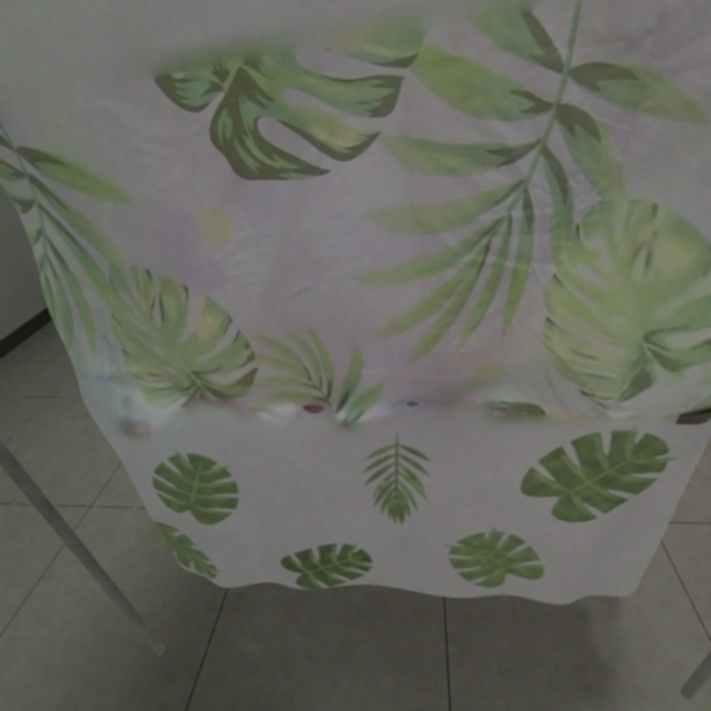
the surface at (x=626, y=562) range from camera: 0.829 m.
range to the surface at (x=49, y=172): 0.520 m.
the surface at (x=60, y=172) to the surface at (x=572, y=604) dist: 1.365 m.
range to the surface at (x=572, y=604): 1.113 m.
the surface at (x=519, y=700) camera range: 0.967 m.
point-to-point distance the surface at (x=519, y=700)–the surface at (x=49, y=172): 1.287 m.
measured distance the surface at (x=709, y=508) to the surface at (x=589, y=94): 1.360 m.
